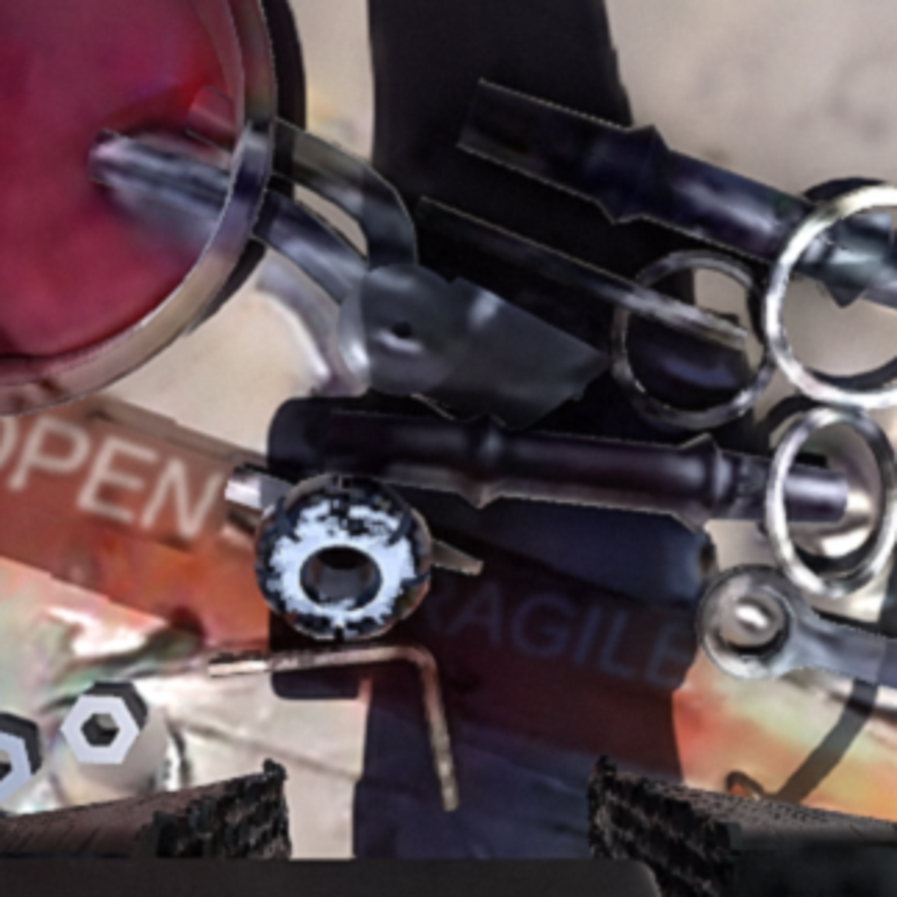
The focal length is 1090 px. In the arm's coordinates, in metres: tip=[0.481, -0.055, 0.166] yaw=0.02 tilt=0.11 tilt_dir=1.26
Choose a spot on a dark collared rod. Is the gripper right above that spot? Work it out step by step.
Dark collared rod: pixel (570, 473)
Going straight down, the gripper lands at: (430, 689)
Gap right in the picture ≈ 0.030 m
Gap up in the picture ≈ 0.052 m
Picture right, in the arm's axes = (cos(yaw), sin(yaw)) = (cos(0.02), sin(0.02)) = (1.000, 0.020)
Picture up, in the arm's axes = (-sin(yaw), cos(yaw)) = (-0.020, 1.000)
Move = gap right · picture right + gap up · picture up = 0.030 · (1.000, 0.020) + 0.052 · (-0.020, 1.000) = (0.029, 0.053) m
New position = tip + move = (0.481, -0.055) + (0.029, 0.053) = (0.510, -0.002) m
Length of the move = √(0.029² + 0.053²) = 0.060 m
Lined up (within 0.02 m)? 0.060 ≥ 0.02, so no
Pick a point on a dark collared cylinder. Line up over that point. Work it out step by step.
Dark collared cylinder: pixel (523, 126)
Going straight down, the gripper lands at: (430, 689)
Gap right in the picture ≈ 0.019 m
Gap up in the picture ≈ 0.127 m
Picture right, in the arm's axes = (cos(yaw), sin(yaw)) = (cos(0.02), sin(0.02)) = (1.000, 0.020)
Picture up, in the arm's axes = (-sin(yaw), cos(yaw)) = (-0.020, 1.000)
Move = gap right · picture right + gap up · picture up = 0.019 · (1.000, 0.020) + 0.127 · (-0.020, 1.000) = (0.016, 0.127) m
New position = tip + move = (0.481, -0.055) + (0.016, 0.127) = (0.497, 0.072) m
Length of the move = √(0.016² + 0.127²) = 0.128 m
Lined up before the move (within 0.02 m)? 0.128 ≥ 0.02, so no
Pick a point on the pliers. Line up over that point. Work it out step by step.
Pliers: pixel (479, 351)
Going straight down, the gripper lands at: (430, 689)
Gap right in the picture ≈ 0.011 m
Gap up in the picture ≈ 0.080 m
Picture right, in the arm's axes = (cos(yaw), sin(yaw)) = (cos(0.02), sin(0.02)) = (1.000, 0.020)
Picture up, in the arm's axes = (-sin(yaw), cos(yaw)) = (-0.020, 1.000)
Move = gap right · picture right + gap up · picture up = 0.011 · (1.000, 0.020) + 0.080 · (-0.020, 1.000) = (0.009, 0.080) m
New position = tip + move = (0.481, -0.055) + (0.009, 0.080) = (0.490, 0.025) m
Length of the move = √(0.009² + 0.080²) = 0.081 m
Lined up before the move (within 0.02 m)? 0.081 ≥ 0.02, so no
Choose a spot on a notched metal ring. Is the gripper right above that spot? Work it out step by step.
Notched metal ring: pixel (298, 576)
Going straight down, the gripper lands at: (430, 689)
Gap right in the picture ≈ -0.029 m
Gap up in the picture ≈ 0.031 m
Picture right, in the arm's axes = (cos(yaw), sin(yaw)) = (cos(0.02), sin(0.02)) = (1.000, 0.020)
Picture up, in the arm's axes = (-sin(yaw), cos(yaw)) = (-0.020, 1.000)
Move = gap right · picture right + gap up · picture up = -0.029 · (1.000, 0.020) + 0.031 · (-0.020, 1.000) = (-0.030, 0.030) m
New position = tip + move = (0.481, -0.055) + (-0.030, 0.030) = (0.451, -0.025) m
Length of the move = √((-0.030)² + 0.030²) = 0.042 m
Lined up (within 0.02 m)? 0.042 ≥ 0.02, so no
